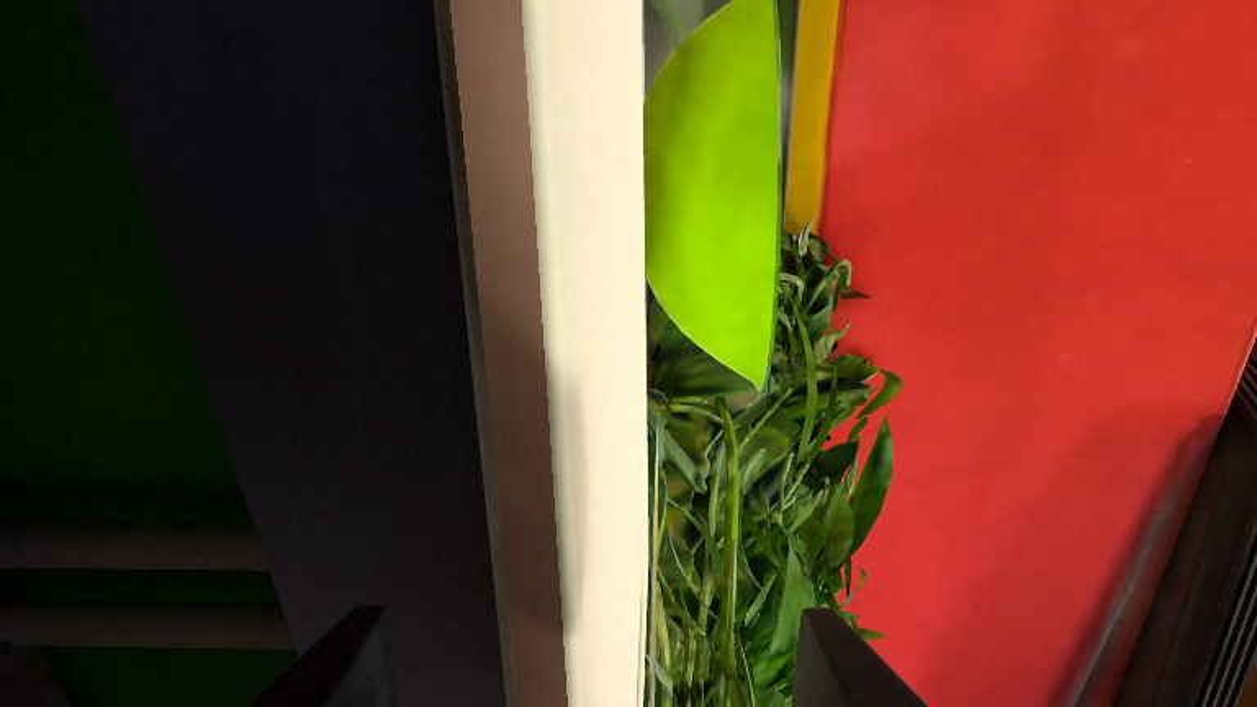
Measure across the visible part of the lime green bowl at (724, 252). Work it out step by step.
Real size ≈ 14.1 cm
Edges: (712, 15), (712, 356)
Size in the image = 356 - 15 = 341 px
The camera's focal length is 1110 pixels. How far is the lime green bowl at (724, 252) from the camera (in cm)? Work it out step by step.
Distance = focal length × real size / size in the image = 1110 × 14.1 / 341 = 45.9 cm
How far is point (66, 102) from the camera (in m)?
0.712
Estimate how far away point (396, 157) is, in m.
0.116
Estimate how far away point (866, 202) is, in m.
0.711
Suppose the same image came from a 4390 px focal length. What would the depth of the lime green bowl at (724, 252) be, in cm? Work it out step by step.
Distance = focal length × real size / size in the image = 4390 × 14.1 / 341 = 181.5 cm
